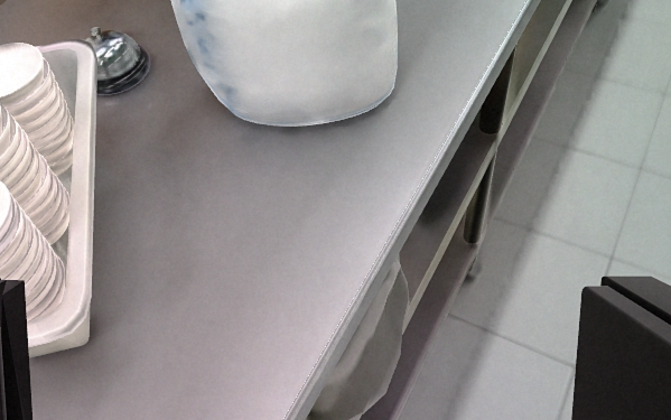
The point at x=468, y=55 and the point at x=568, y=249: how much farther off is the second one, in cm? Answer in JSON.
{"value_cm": 81}
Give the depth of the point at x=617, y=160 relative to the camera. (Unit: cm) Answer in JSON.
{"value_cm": 161}
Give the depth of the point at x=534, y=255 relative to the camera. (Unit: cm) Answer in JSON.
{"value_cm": 147}
